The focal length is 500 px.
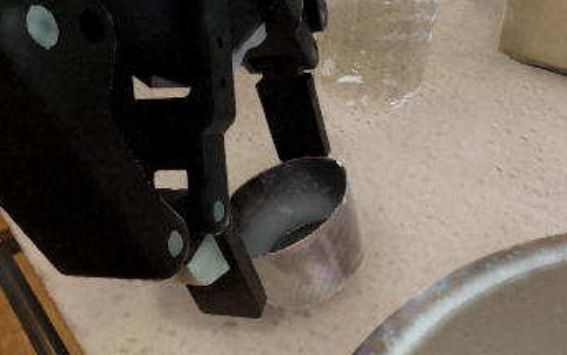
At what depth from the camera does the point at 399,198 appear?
238 mm

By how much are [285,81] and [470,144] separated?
0.426ft

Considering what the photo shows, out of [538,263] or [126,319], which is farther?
[126,319]

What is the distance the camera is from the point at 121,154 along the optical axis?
0.311ft

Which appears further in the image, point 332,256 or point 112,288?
point 112,288

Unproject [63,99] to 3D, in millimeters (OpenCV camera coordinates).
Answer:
(-34, -12, 84)

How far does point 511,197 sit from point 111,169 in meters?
0.205

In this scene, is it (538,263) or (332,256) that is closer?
(538,263)

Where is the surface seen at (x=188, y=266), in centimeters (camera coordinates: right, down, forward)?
(-2.3, 2.2, 12.4)

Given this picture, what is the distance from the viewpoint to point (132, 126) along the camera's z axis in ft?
0.410

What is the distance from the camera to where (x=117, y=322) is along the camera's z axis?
0.624ft

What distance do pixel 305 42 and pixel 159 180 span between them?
10.7 centimetres

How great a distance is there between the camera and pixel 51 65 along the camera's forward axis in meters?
0.082

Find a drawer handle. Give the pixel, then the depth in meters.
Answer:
(30, 312), 0.275 meters

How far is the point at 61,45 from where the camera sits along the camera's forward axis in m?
0.084

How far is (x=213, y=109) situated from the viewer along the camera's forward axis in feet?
0.383

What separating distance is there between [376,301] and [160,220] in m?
0.117

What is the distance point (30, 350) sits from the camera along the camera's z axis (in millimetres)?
1180
